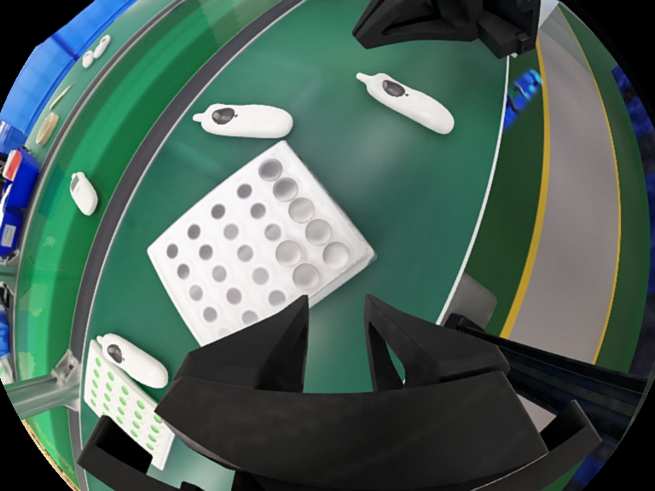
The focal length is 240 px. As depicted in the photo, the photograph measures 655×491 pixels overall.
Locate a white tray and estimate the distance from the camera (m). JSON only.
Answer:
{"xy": [230, 240], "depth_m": 0.179}

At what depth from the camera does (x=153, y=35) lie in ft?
0.920

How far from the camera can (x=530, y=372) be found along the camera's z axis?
0.305m

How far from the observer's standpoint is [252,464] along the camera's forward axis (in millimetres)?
26

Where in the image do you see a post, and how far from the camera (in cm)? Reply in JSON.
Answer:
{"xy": [76, 360], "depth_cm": 18.6}

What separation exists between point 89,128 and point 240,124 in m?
0.359

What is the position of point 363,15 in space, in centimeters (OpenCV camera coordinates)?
(2.2, -13.8, 9.9)

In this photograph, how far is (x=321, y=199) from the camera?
0.183m

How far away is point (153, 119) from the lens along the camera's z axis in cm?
24.4

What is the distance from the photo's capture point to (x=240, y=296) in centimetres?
17.5

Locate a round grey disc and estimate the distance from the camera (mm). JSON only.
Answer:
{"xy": [309, 280], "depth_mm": 175}

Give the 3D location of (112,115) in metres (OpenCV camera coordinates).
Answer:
(-0.359, -0.217, 0.251)

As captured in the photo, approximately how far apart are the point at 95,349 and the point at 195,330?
0.191m

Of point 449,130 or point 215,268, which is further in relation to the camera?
point 449,130

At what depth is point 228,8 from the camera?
0.280 meters

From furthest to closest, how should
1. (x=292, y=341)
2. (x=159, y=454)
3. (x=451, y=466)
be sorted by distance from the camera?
(x=159, y=454) > (x=292, y=341) > (x=451, y=466)

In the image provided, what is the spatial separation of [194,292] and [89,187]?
25.4 cm

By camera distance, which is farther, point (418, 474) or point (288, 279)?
point (288, 279)

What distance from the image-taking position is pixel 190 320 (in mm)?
172

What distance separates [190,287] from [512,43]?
285 millimetres

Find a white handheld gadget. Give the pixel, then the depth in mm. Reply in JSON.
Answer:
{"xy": [252, 116], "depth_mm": 204}
